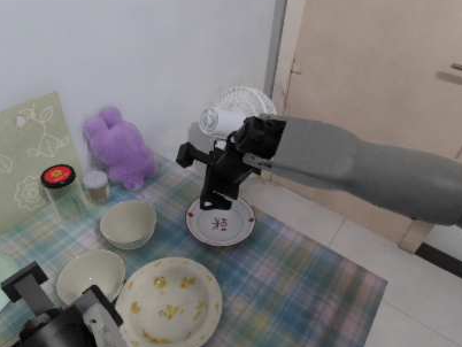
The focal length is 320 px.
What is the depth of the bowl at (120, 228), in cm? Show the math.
True size ≈ 13.3 cm
Opposite edges: (110, 242), (149, 204)
Size in the image = √((149 - 110)² + (242 - 204)²) = 54 px
Depth = focal length · true size / size in the image = 320 · 13.3 / 54 = 78.8 cm
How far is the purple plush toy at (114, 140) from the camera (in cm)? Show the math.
True size ≈ 21.8 cm
Opposite edges: (98, 116), (143, 182)
Size in the image = √((143 - 98)² + (182 - 116)²) = 80 px
Depth = focal length · true size / size in the image = 320 · 21.8 / 80 = 87.2 cm
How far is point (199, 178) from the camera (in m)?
0.996
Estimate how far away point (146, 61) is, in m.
0.974
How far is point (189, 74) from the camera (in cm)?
116.9
